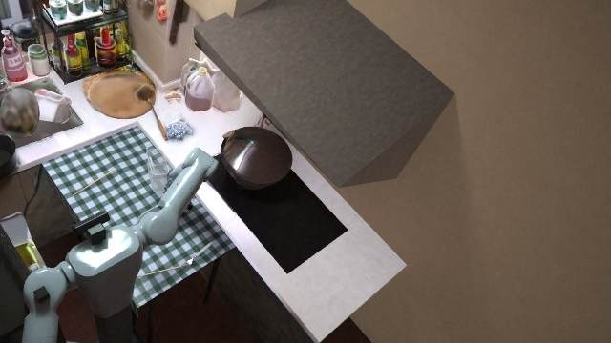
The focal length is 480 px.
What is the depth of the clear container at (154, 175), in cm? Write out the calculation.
Real size ~ 21.4 cm
Opposite edges: (156, 148), (160, 192)
Size in pixels = sqrt((160 - 156)**2 + (192 - 148)**2) = 44 px
Distance = focal length * real size / size in pixels = 480 * 21.4 / 44 = 233.5 cm
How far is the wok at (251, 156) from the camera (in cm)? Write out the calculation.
Real size ~ 35.5 cm
Opposite edges: (221, 156), (291, 156)
Size in pixels = 291 - 221 = 70 px
Distance = focal length * real size / size in pixels = 480 * 35.5 / 70 = 243.4 cm
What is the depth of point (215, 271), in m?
2.50
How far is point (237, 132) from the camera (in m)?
2.43
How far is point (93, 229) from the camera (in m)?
1.52
